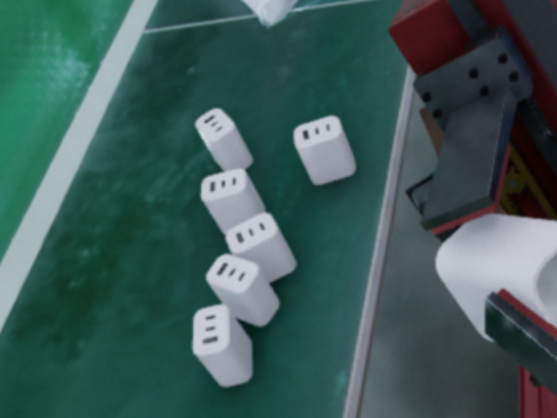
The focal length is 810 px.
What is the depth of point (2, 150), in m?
0.956
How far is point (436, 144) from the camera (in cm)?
130.7
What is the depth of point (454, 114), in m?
0.312
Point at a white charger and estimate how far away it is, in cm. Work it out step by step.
Position in the image: (233, 286)
Edge pixels: (217, 258), (271, 318)
Size in pixels = sqrt((271 - 217)**2 + (318 - 258)**2) = 81 px
Real size ~ 6.6 cm
Distance = focal length * real size / size in pixels = 810 * 6.6 / 81 = 66.0 cm
